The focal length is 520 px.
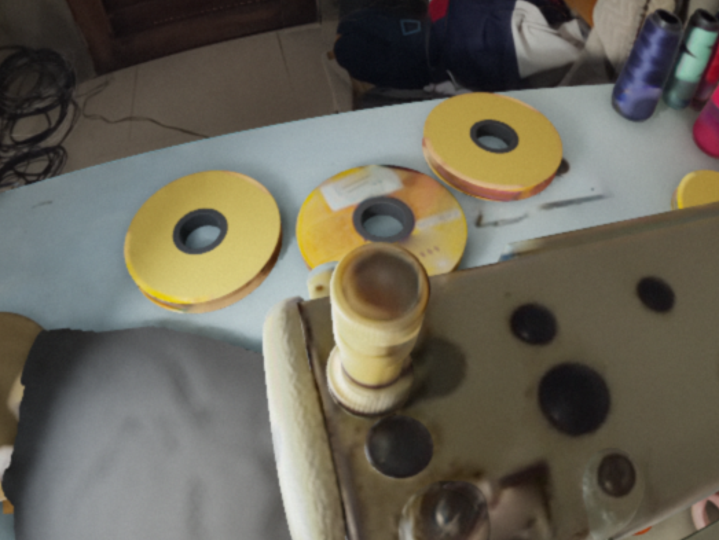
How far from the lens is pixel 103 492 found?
253 millimetres

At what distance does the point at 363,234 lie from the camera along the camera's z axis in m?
0.36

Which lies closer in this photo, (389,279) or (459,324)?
(389,279)

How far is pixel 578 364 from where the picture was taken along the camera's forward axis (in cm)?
10.2

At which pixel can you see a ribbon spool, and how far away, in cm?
(160, 220), 37.2 cm

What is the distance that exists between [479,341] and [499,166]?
12.56 inches

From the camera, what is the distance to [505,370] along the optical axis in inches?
4.00

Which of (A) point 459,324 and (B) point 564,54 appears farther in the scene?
(B) point 564,54

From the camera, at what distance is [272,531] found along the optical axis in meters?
0.25

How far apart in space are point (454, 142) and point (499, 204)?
0.06 meters

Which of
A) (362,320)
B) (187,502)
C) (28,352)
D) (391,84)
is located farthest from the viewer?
(391,84)

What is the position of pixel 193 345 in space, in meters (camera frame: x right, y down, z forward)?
(-0.104, 0.047, 0.311)

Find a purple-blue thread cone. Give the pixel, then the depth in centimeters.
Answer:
[641,73], 41.5 centimeters

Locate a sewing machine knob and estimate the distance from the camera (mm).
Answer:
(370, 333), 69 mm

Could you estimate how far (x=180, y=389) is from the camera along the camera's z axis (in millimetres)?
290

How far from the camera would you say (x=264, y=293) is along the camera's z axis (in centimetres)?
35.6

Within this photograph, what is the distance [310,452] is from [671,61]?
1.584 feet

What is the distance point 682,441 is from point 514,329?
46 millimetres

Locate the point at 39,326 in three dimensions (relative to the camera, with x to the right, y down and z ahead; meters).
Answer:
(-0.234, 0.041, 0.327)

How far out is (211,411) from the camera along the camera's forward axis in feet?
0.93
